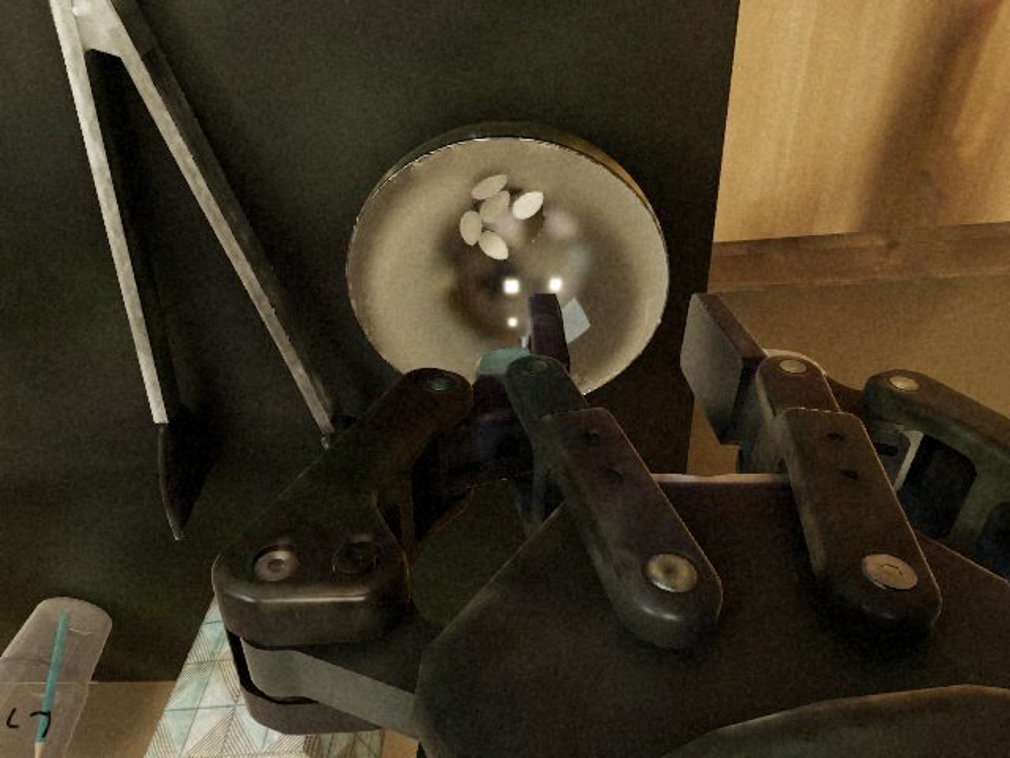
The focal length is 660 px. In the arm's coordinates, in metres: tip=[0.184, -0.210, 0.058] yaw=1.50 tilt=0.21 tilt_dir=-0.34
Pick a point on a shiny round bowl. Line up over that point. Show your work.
Shiny round bowl: at (448, 283)
Going straight down, the gripper lands at: (593, 159)
Error right in the picture: about -0.058 m
Error up in the picture: about -0.067 m
Picture right, in the arm's axes = (cos(yaw), sin(yaw)) = (cos(1.50), sin(1.50)) = (0.071, 0.997)
Picture up, in the arm's axes = (-sin(yaw), cos(yaw)) = (-0.997, 0.071)
Move = error right * picture right + error up * picture up = -0.058 * (0.071, 0.997) + (-0.067) * (-0.997, 0.071) = (0.063, -0.063) m
Goal = tip + move = (0.184, -0.210) + (0.063, -0.063) = (0.247, -0.273) m
Length of the move = sqrt(0.063^2 + (-0.063)^2) = 0.089 m
Lined up already (within 0.02 m)? 0.089 >= 0.02, so no
